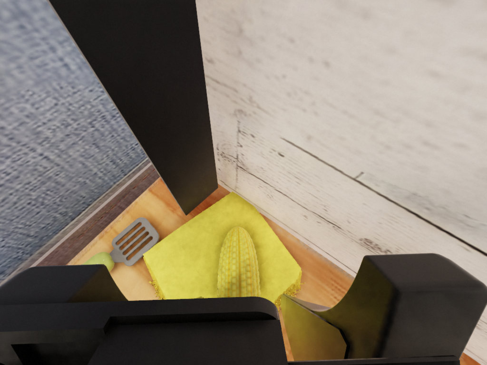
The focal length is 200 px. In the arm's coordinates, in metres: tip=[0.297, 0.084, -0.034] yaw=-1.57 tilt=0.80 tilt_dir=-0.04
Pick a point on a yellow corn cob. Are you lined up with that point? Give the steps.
Yellow corn cob: at (234, 268)
Spot straight below the gripper: (241, 297)
Error right in the picture ≈ -0.005 m
Error up in the picture ≈ 0.022 m
Picture right, in the arm's axes = (cos(yaw), sin(yaw)) = (cos(-1.57), sin(-1.57)) = (0.001, -1.000)
Picture up, in the arm's axes = (-sin(yaw), cos(yaw)) = (1.000, 0.001)
Move = error right · picture right + error up · picture up = -0.005 · (0.001, -1.000) + 0.022 · (1.000, 0.001) = (0.022, 0.005) m
Goal = tip + move = (0.297, 0.084) + (0.022, 0.005) = (0.319, 0.089) m
Distance to move = √(0.022² + 0.005²) = 0.023 m
Lined up (within 0.02 m)? 0.023 ≥ 0.02, so no
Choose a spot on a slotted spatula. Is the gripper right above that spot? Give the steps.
Slotted spatula: at (116, 254)
Spot straight below the gripper: (241, 297)
Error right in the picture ≈ -0.110 m
Error up in the picture ≈ 0.037 m
Picture right, in the arm's axes = (cos(yaw), sin(yaw)) = (cos(-1.57), sin(-1.57)) = (0.001, -1.000)
Picture up, in the arm's axes = (-sin(yaw), cos(yaw)) = (1.000, 0.001)
Move = error right · picture right + error up · picture up = -0.110 · (0.001, -1.000) + 0.037 · (1.000, 0.001) = (0.037, 0.110) m
Goal = tip + move = (0.297, 0.084) + (0.037, 0.110) = (0.334, 0.194) m
Distance to move = √(0.037² + 0.110²) = 0.116 m
Lined up (within 0.02 m)? 0.116 ≥ 0.02, so no
